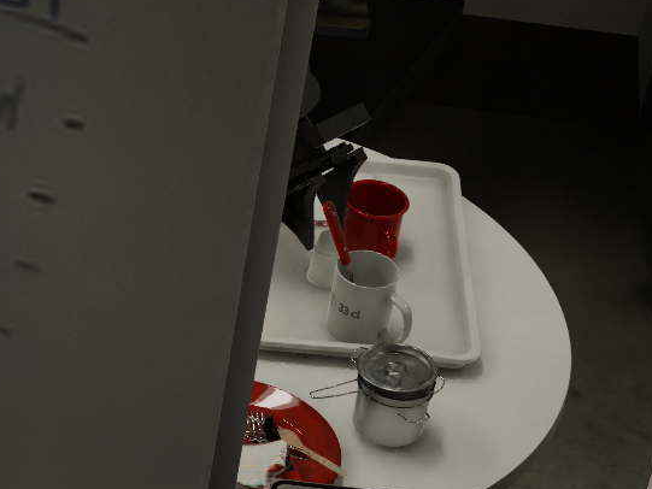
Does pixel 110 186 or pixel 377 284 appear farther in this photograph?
pixel 377 284

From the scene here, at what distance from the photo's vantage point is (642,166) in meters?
5.099

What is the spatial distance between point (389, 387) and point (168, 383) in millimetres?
1097

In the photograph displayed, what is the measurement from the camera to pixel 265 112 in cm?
180.6

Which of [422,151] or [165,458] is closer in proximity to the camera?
[165,458]

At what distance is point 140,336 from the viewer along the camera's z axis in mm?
1922

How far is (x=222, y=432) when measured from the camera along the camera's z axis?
1.968 meters

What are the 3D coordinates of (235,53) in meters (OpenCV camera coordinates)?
(-0.064, -0.135, 1.778)

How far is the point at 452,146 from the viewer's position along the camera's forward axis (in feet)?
16.591

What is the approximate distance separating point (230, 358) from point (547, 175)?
3145 mm

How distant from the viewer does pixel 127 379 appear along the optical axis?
6.383 ft

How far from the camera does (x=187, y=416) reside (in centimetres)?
196.6

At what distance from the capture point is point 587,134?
203.59 inches

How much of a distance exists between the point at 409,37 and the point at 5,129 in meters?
3.433

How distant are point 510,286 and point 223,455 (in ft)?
4.788

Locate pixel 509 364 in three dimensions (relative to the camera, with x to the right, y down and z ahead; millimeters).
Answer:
(237, 155, 3254)

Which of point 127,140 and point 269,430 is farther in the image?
point 269,430
